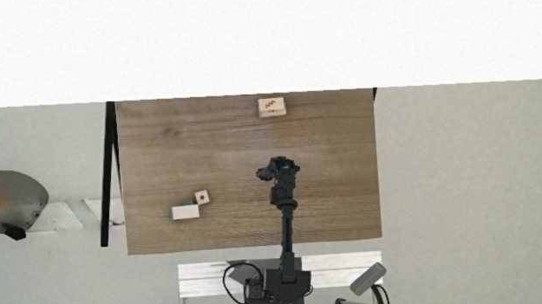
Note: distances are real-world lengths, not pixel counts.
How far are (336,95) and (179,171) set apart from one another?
1.406ft

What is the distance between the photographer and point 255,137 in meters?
4.450

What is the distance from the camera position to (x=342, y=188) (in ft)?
14.696

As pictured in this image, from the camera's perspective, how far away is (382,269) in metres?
4.122

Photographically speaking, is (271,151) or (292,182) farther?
(271,151)

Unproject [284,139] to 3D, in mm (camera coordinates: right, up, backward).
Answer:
(32, 30, -4461)

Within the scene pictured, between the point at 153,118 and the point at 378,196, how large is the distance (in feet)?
1.912

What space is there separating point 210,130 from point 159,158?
0.461 ft

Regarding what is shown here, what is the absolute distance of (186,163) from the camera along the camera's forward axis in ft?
14.502

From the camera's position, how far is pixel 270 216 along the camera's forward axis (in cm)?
444.7

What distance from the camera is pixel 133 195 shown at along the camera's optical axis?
4396 millimetres

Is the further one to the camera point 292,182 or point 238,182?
point 238,182

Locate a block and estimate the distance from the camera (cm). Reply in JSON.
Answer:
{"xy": [271, 102], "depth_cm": 441.4}

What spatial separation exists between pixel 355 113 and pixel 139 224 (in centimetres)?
59.6

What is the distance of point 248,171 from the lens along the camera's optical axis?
4.444 m

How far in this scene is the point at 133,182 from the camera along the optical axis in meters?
4.397

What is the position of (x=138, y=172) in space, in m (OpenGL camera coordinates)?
(-0.318, -0.050, -4.400)
